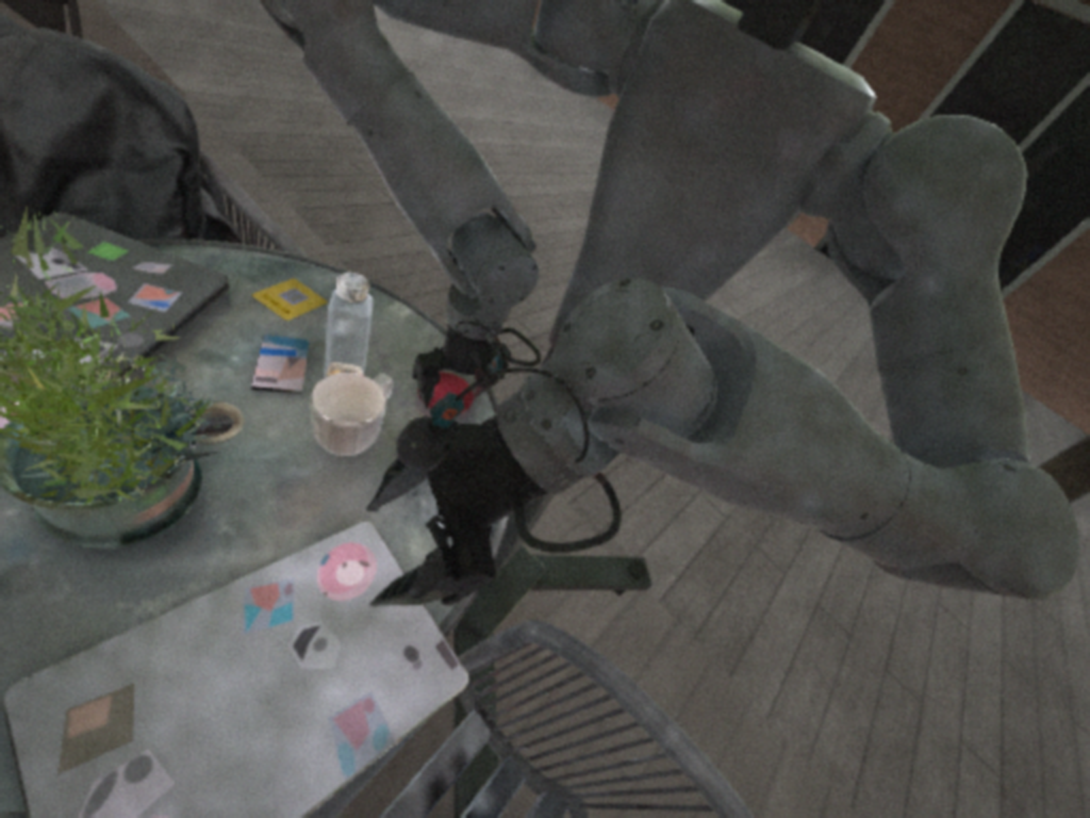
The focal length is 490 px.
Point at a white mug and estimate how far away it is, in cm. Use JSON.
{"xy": [348, 431], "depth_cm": 58.7}
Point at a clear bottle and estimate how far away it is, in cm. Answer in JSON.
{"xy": [345, 350], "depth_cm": 63.9}
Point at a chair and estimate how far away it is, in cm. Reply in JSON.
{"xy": [722, 799], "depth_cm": 53.7}
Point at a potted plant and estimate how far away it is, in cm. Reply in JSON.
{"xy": [116, 499], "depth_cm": 42.6}
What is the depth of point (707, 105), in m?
0.455
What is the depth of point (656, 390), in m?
0.281
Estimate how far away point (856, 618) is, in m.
1.791
